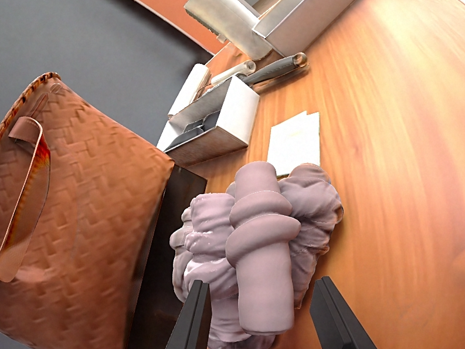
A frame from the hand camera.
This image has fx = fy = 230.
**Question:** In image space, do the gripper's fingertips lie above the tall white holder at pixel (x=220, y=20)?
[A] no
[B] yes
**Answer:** [A]

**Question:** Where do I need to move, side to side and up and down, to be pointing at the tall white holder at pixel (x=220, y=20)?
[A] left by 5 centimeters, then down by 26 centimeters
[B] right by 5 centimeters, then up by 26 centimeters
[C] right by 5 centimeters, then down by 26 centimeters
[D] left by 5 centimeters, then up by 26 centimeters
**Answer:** [D]

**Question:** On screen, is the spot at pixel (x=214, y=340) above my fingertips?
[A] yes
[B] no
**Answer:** [B]

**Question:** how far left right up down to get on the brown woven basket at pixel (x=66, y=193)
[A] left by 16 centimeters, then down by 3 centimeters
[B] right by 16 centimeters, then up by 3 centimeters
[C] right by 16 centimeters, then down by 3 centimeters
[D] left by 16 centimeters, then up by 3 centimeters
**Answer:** [D]

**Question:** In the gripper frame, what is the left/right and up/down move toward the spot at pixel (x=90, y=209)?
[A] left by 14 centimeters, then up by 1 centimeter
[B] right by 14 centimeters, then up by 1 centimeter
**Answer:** [A]

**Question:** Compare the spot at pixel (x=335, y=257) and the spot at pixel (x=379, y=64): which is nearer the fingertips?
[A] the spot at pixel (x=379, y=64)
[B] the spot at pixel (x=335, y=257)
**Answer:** [B]

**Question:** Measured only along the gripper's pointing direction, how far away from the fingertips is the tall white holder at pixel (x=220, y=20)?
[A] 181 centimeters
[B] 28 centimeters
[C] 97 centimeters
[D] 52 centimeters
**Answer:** [B]

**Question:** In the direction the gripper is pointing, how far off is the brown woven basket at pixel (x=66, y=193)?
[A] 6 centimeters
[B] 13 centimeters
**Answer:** [A]

